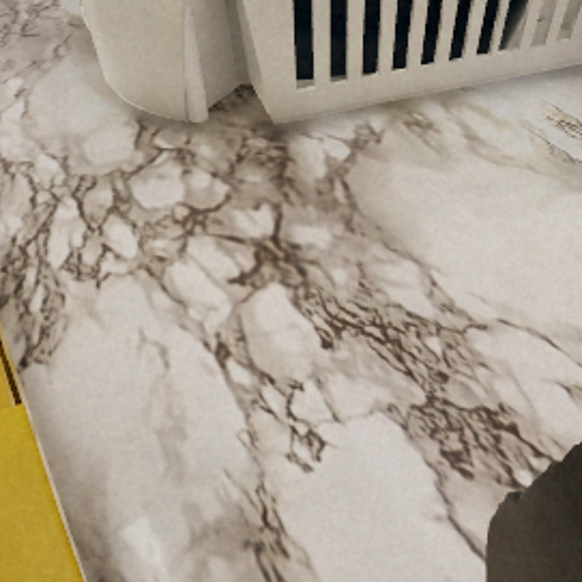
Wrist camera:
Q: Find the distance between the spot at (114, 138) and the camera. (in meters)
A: 0.318 m
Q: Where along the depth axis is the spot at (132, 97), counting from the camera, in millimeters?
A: 326 mm
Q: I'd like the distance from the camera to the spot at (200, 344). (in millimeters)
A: 232 mm
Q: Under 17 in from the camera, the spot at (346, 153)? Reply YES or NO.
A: YES
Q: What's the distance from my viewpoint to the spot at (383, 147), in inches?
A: 12.3 in
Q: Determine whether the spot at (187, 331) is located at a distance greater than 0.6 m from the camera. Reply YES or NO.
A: NO
